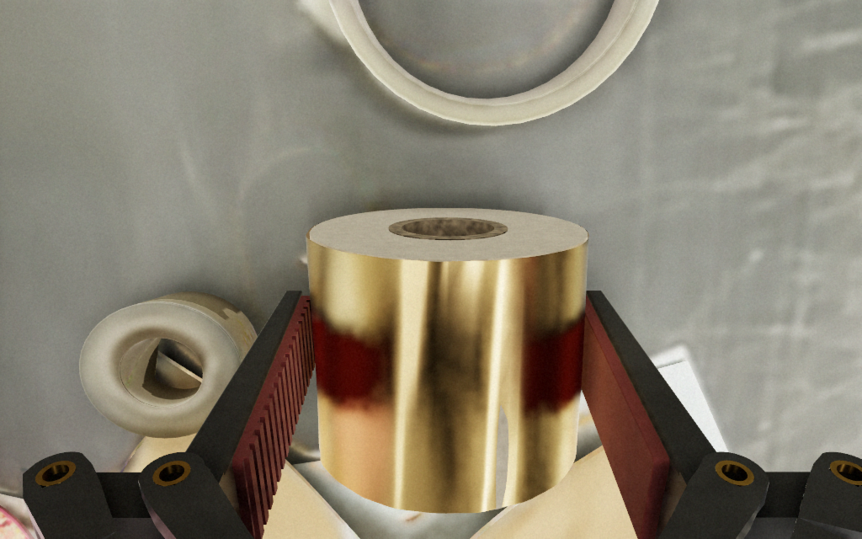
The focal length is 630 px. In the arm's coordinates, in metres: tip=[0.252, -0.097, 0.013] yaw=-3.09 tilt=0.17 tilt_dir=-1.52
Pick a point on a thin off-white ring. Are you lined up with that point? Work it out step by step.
Thin off-white ring: at (605, 56)
Going straight down, the gripper lands at: (442, 294)
Gap right in the image ~ 0.043 m
Gap up in the image ~ 0.074 m
Image right, in the arm's axes = (cos(yaw), sin(yaw)) = (cos(-3.09), sin(-3.09)) = (-0.999, -0.052)
Image up, in the arm's axes = (-sin(yaw), cos(yaw)) = (0.052, -0.999)
Move = gap right * image right + gap up * image up = 0.043 * (-0.999, -0.052) + 0.074 * (0.052, -0.999) = (-0.039, -0.076) m
New position = tip + move = (0.252, -0.097) + (-0.039, -0.076) = (0.213, -0.173) m
Distance to move = sqrt((-0.039)**2 + (-0.076)**2) = 0.085 m
Lined up (within 0.02 m)? 0.085 >= 0.02, so no
